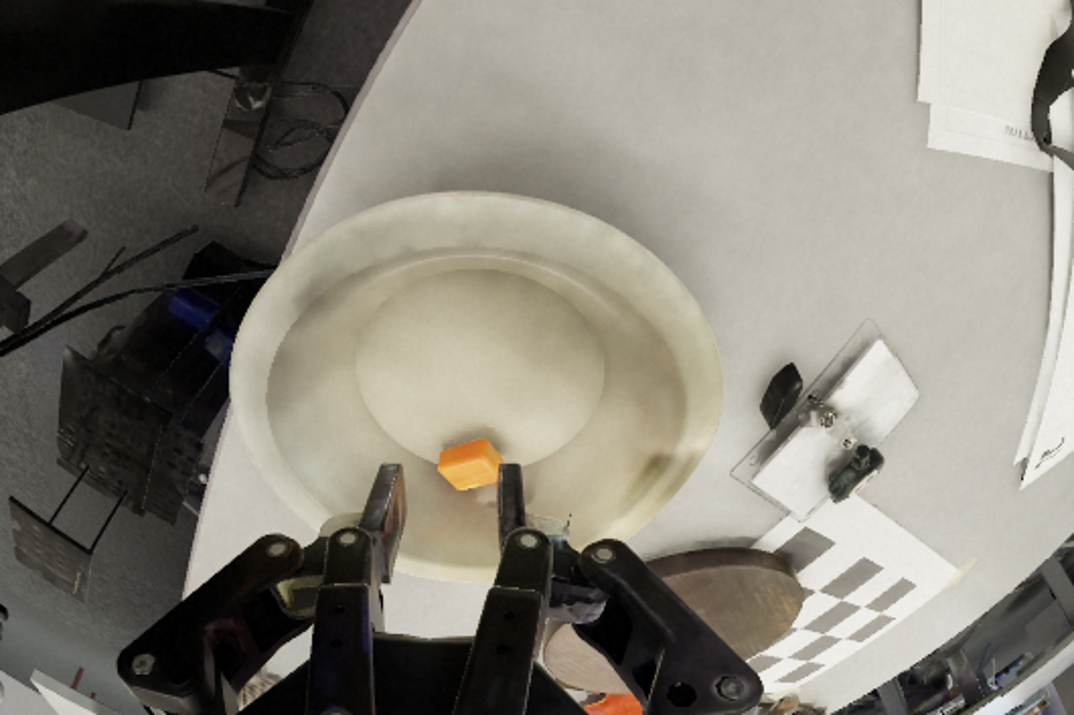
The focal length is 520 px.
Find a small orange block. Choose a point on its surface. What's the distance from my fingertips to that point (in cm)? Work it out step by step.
Where the fingertips would meet: pixel (449, 487), depth ≈ 17.4 cm
Small orange block: pixel (473, 464), depth ≈ 19.5 cm
Forward = object depth - fingertip depth = 19.5 - 17.4 = 2.1 cm
Right of the fingertips ≈ 0.7 cm
Down from the fingertips ≈ -0.4 cm
Distance = √(forward² + right² + down²) = √(2.1² + 0.7² + (-0.4)²) = 2.2 cm
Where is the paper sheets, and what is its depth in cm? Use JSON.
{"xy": [991, 65], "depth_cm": 10.5}
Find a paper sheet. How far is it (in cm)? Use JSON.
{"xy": [1060, 270], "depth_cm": 14.6}
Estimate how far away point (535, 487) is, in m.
0.209
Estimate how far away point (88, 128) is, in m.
0.747
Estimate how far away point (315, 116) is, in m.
0.782
